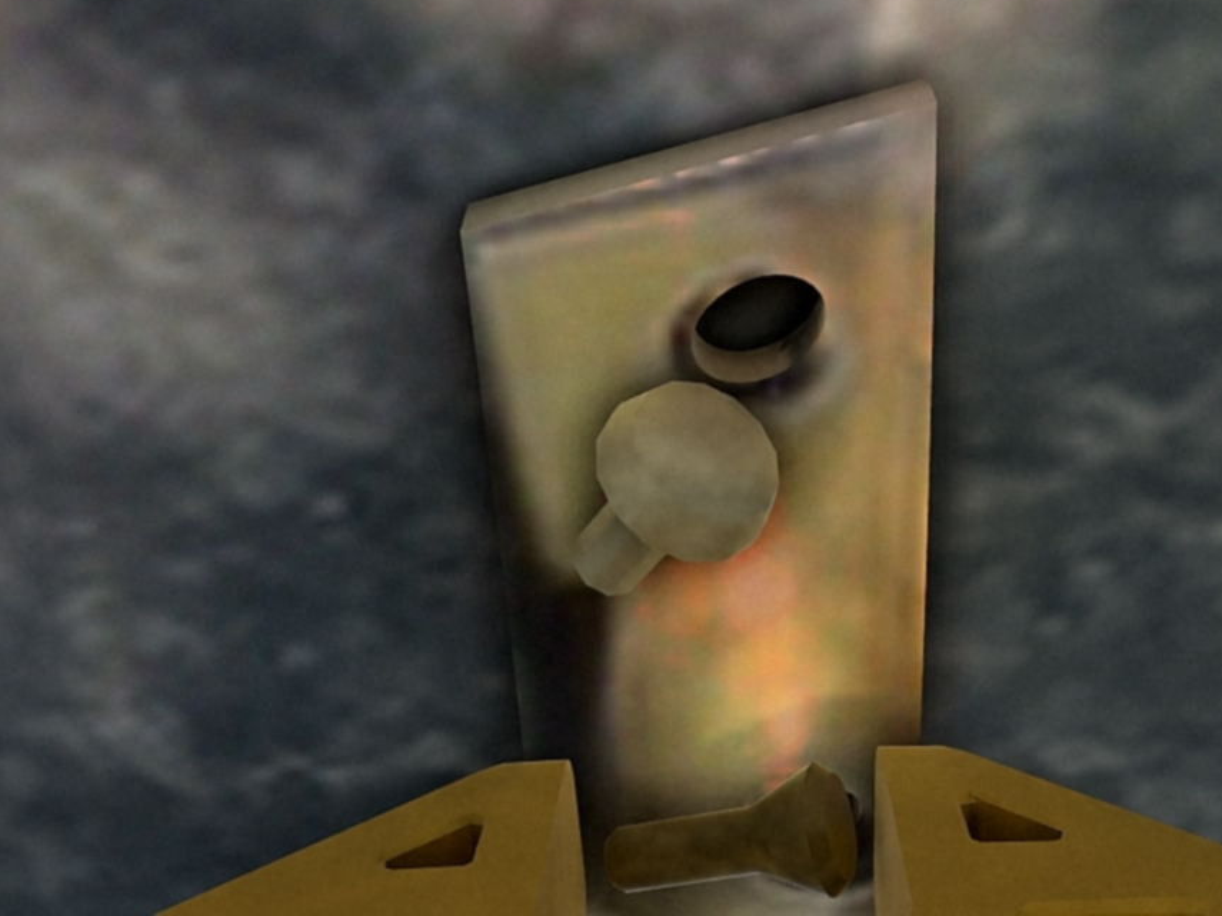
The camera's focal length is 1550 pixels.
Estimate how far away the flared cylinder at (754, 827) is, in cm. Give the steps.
True size ≈ 1.4 cm
Edges: (628, 824), (856, 831)
Apparent size = sqrt((856 - 628)^2 + (831 - 824)^2) = 228 px
Distance = focal length * true size / apparent size = 1550 * 1.4 / 228 = 9.5 cm
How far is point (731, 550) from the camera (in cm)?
8.5
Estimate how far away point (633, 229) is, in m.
0.09
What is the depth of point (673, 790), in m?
0.11
